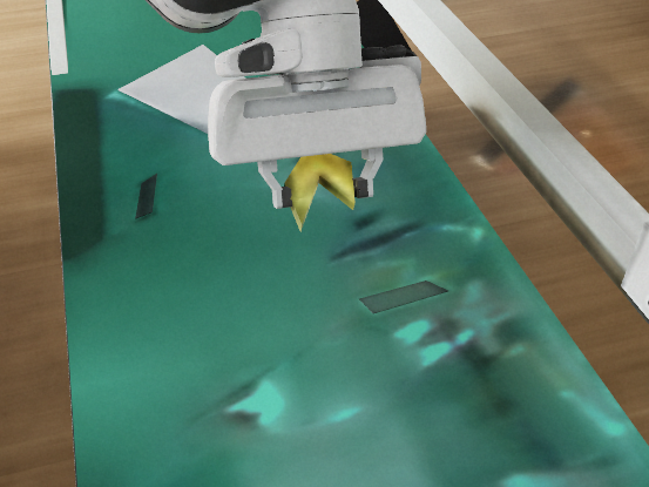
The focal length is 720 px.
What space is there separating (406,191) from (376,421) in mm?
363

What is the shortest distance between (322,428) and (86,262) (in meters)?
0.370

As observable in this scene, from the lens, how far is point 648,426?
159.9cm

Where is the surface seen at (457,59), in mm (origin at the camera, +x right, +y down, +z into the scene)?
(182, -257, 1003)

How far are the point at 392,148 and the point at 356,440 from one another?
482 millimetres

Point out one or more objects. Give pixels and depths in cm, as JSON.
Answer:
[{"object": "yellow notched block", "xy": [338, 184], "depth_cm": 68.5}]

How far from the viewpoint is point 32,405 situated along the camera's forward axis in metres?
1.568

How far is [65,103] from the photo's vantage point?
113.8 cm

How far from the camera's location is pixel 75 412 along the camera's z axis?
748 millimetres

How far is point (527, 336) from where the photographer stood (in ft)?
2.760

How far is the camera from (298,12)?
596 millimetres

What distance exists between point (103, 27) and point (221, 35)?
22.8 centimetres

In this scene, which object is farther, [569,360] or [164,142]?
[164,142]

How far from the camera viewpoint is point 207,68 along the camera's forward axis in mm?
1218

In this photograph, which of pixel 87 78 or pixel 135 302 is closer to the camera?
pixel 135 302

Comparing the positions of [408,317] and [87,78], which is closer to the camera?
[408,317]

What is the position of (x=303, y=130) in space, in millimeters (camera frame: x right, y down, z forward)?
(-20, -101, 640)

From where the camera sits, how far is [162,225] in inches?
37.26
